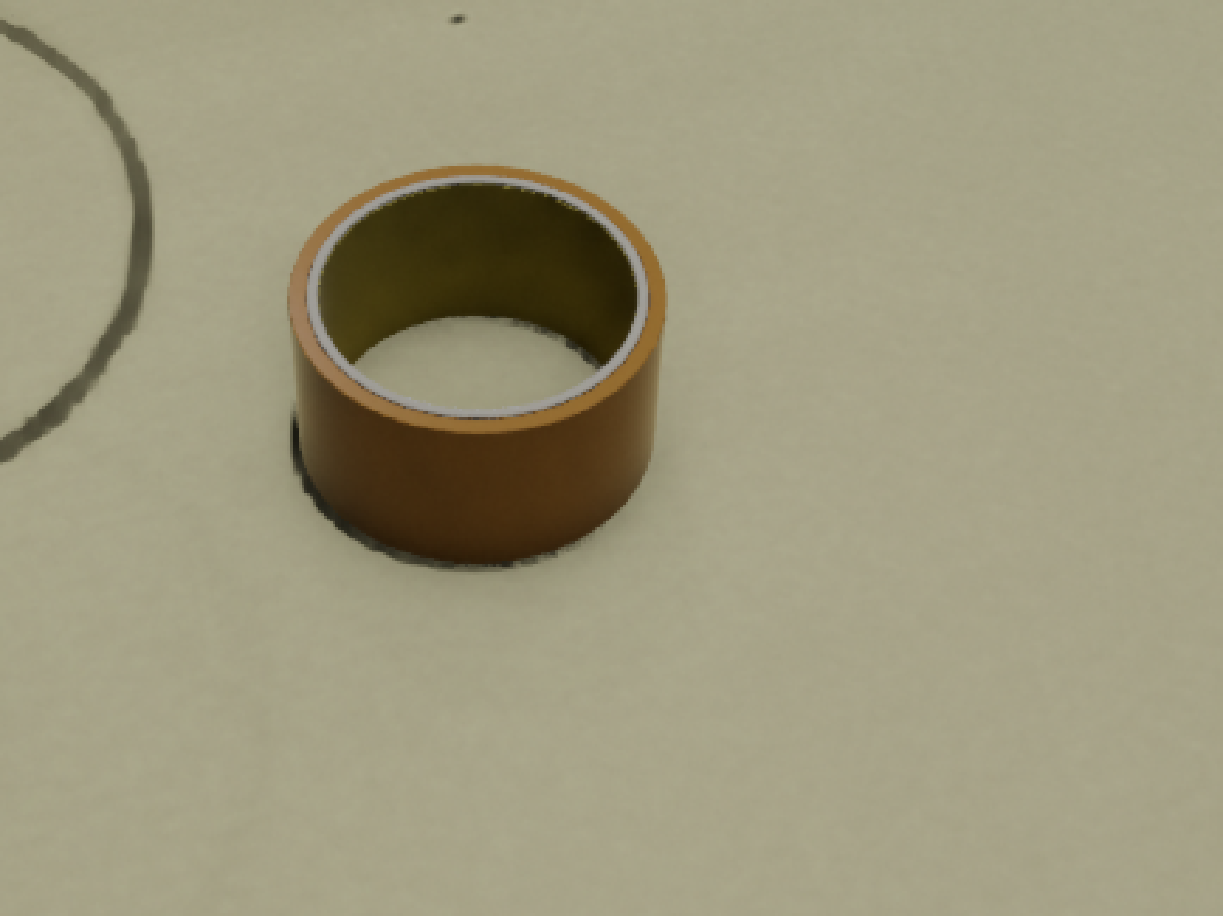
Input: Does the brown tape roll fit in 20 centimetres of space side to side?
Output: Yes.
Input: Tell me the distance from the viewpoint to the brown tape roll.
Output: 59 centimetres.
